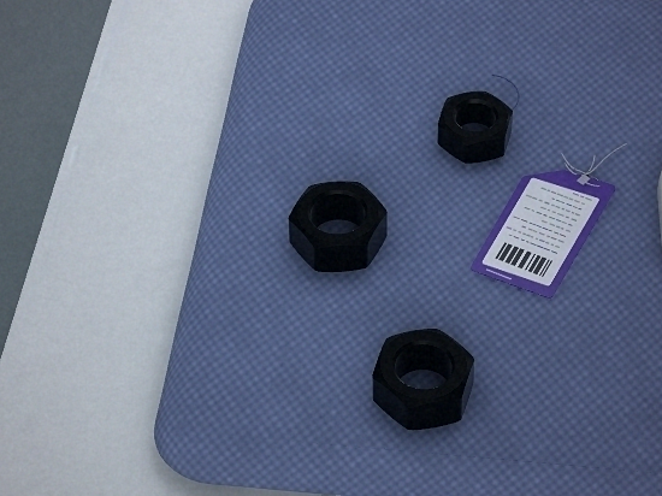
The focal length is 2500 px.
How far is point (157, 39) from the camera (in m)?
1.75
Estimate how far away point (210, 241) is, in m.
1.59
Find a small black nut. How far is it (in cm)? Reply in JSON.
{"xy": [461, 139], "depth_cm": 160.9}
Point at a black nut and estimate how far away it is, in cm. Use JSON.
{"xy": [368, 212], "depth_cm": 156.1}
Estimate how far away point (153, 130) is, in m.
1.69
